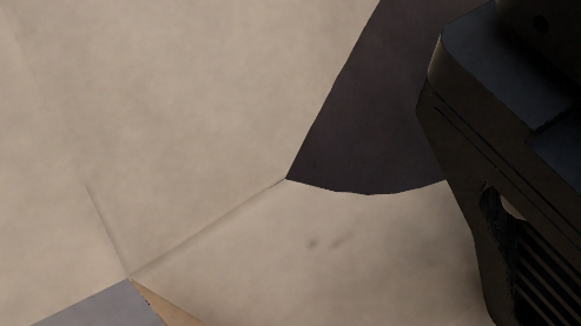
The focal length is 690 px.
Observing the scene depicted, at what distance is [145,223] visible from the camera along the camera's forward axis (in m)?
0.116

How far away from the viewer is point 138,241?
0.383ft

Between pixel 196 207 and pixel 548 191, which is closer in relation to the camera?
pixel 548 191

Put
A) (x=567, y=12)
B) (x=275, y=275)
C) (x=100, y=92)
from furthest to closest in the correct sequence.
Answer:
(x=275, y=275) → (x=100, y=92) → (x=567, y=12)

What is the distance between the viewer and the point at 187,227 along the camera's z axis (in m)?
0.122

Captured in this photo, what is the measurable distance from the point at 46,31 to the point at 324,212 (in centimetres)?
6.4

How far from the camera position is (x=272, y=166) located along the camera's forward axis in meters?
0.131

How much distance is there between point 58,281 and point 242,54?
1.95 inches

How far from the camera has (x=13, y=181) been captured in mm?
101

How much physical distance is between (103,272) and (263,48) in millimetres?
48

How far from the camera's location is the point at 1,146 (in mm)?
99

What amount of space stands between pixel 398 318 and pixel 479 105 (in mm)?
69

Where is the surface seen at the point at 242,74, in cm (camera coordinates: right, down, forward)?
(-0.9, -1.6, 12.3)

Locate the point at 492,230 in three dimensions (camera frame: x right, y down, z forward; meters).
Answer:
(0.036, 0.012, 0.125)

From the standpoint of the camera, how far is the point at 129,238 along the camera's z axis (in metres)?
0.116

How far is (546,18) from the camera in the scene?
3.45 inches

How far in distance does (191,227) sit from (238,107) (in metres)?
0.023

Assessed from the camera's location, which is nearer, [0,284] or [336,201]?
[0,284]

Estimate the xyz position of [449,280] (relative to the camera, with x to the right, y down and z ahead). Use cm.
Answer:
(3.6, 2.6, 15.6)

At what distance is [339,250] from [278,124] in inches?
1.18

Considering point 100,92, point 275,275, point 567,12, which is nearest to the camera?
point 567,12

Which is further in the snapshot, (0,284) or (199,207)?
(199,207)

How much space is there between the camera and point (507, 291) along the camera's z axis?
142 millimetres
